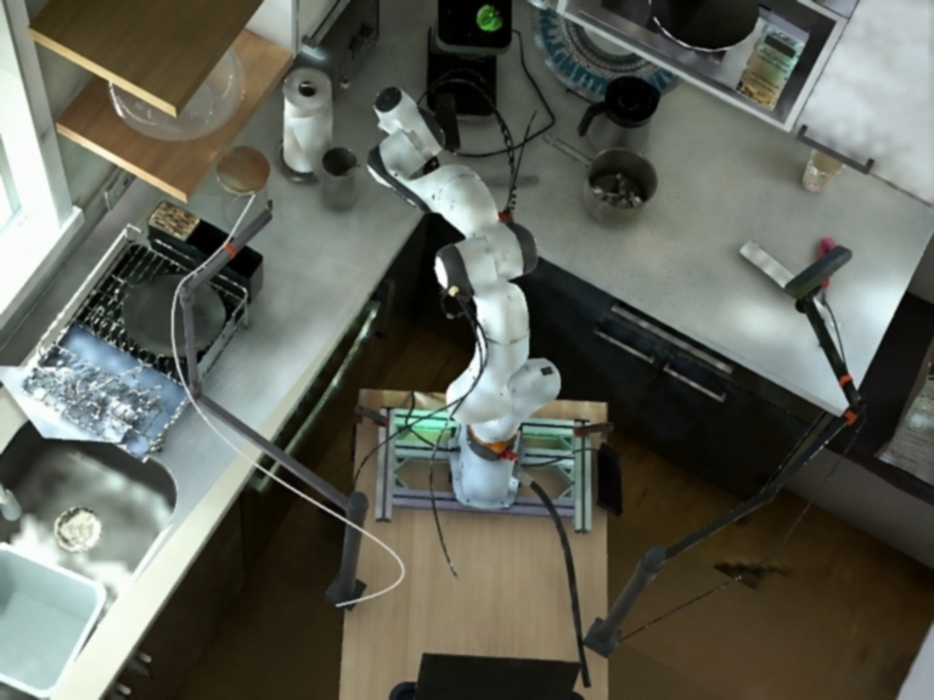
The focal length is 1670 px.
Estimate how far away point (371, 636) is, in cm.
376.2
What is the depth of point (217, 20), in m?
3.158
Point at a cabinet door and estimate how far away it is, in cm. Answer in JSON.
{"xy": [726, 430], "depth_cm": 436.3}
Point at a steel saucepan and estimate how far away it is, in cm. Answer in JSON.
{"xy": [639, 165], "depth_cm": 407.9}
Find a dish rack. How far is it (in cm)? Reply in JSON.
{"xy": [135, 402], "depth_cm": 366.9}
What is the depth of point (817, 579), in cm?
472.6
